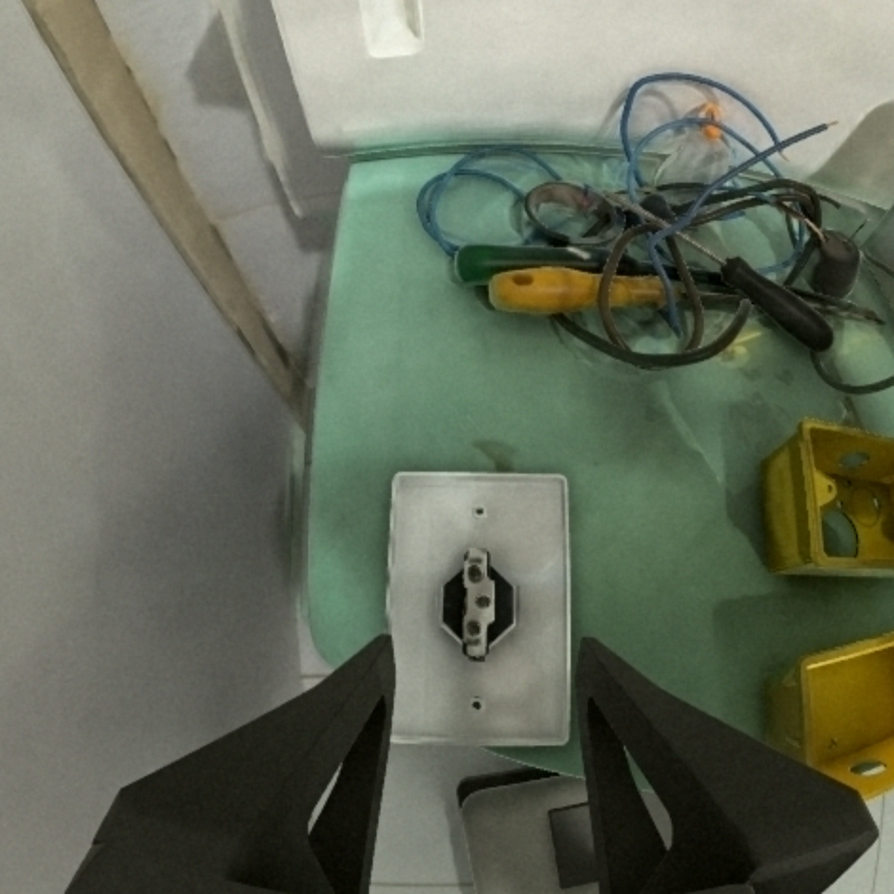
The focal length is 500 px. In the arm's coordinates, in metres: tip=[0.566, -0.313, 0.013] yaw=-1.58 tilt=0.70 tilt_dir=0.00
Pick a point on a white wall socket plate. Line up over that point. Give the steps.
White wall socket plate: pixel (493, 638)
Where the gripper would land: (483, 653)
Gap right in the image ≈ 0.004 m
Gap up in the image ≈ 0.006 m
Image right, in the arm's axes = (cos(yaw), sin(yaw)) = (cos(-1.58), sin(-1.58)) = (-0.009, -1.000)
Image up, in the arm's axes = (-sin(yaw), cos(yaw)) = (1.000, -0.009)
Move = gap right × image right + gap up × image up = 0.004 × (-0.009, -1.000) + 0.006 × (1.000, -0.009) = (0.006, -0.004) m
Goal = tip + move = (0.566, -0.313) + (0.006, -0.004) = (0.572, -0.317) m
Distance to move = √(0.006² + (-0.004)²) = 0.007 m
Lined up already (within 0.02 m)? 0.007 < 0.02, so yes
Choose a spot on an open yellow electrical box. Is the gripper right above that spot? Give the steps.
Open yellow electrical box: pixel (891, 550)
Where the gripper would land: (483, 653)
Gap right in the image ≈ 0.230 m
Gap up in the image ≈ 0.043 m
Image right, in the arm's axes = (cos(yaw), sin(yaw)) = (cos(-1.58), sin(-1.58)) = (-0.009, -1.000)
Image up, in the arm's axes = (-sin(yaw), cos(yaw)) = (1.000, -0.009)
Move = gap right × image right + gap up × image up = 0.230 × (-0.009, -1.000) + 0.043 × (1.000, -0.009) = (0.041, -0.230) m
Goal = tip + move = (0.566, -0.313) + (0.041, -0.230) = (0.607, -0.543) m
Distance to move = √(0.041² + (-0.230)²) = 0.234 m
Lined up (within 0.02 m)? 0.234 ≥ 0.02, so no
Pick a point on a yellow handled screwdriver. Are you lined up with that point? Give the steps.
Yellow handled screwdriver: pixel (535, 288)
Where the gripper would land: (483, 653)
Gap right in the image ≈ 0.024 m
Gap up in the image ≈ 0.170 m
Image right, in the arm's axes = (cos(yaw), sin(yaw)) = (cos(-1.58), sin(-1.58)) = (-0.009, -1.000)
Image up, in the arm's axes = (-sin(yaw), cos(yaw)) = (1.000, -0.009)
Move = gap right × image right + gap up × image up = 0.024 × (-0.009, -1.000) + 0.170 × (1.000, -0.009) = (0.170, -0.026) m
Goal = tip + move = (0.566, -0.313) + (0.170, -0.026) = (0.736, -0.339) m
Distance to move = √(0.170² + (-0.026)²) = 0.172 m
Lined up (within 0.02 m)? 0.172 ≥ 0.02, so no
